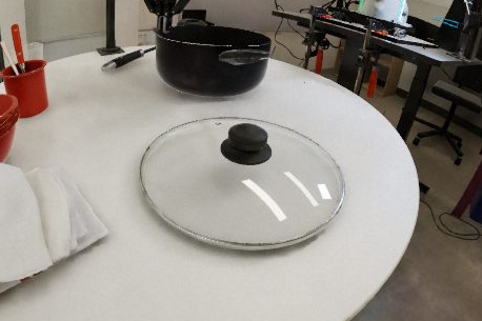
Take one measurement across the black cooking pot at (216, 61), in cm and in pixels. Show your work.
Actual size ~ 22.0 cm
Edges: (155, 48), (266, 72)
Size in the image = sqrt((266 - 155)**2 + (72 - 48)**2) = 114 px
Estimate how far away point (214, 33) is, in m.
0.675
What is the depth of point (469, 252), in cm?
111.8
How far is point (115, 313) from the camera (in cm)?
16.1
